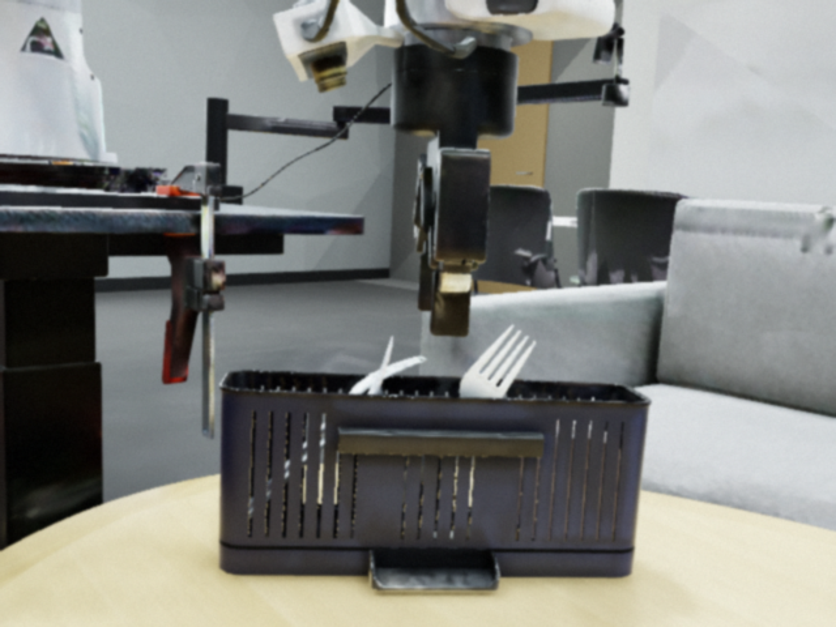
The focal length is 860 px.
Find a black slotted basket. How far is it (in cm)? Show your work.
Position in the image: (506, 433)
Endpoints: (219, 477), (640, 491)
Size in the image = sqrt((640 - 219)^2 + (491 - 477)^2) = 421 px
Real size ≈ 25.2 cm
Distance = focal length * real size / size in the image = 860 * 25.2 / 421 = 51.5 cm
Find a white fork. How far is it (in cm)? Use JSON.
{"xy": [483, 388], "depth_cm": 50.7}
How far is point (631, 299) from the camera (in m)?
1.67
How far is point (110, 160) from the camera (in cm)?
89.5
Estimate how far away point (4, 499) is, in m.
0.78
